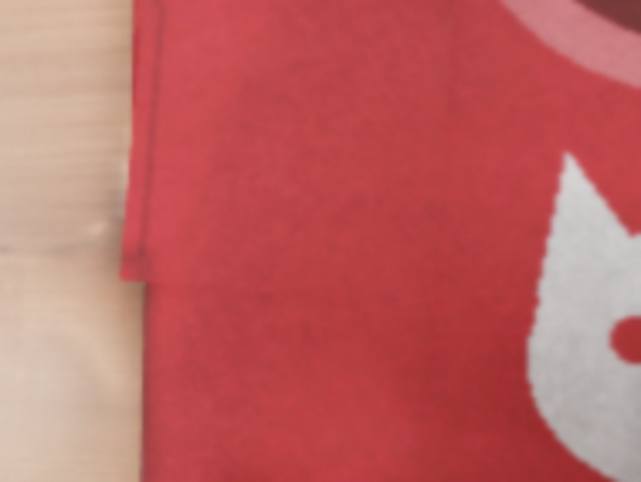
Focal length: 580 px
Query: Depth to point <211, 402>, please.
Options: 25.4 cm | 15.2 cm
Result: 15.2 cm
Query: Distance of point <252, 283> from the lens?
Options: 31.5 cm | 11.3 cm | 15.9 cm | 22.4 cm
Result: 15.9 cm
Query: how far away is point <384, 269> from the camera in this shot
Options: 8.0 cm | 16.8 cm | 3.8 cm | 35.5 cm
Result: 16.8 cm
Query: Find the distance between point <517, 439> and point <510, 117>.
Options: 4.3 cm | 8.5 cm
Result: 8.5 cm
Query: Distance of point <517, 439> from the lens?
Options: 4.5 cm | 17.2 cm | 8.8 cm | 2.3 cm
Result: 17.2 cm
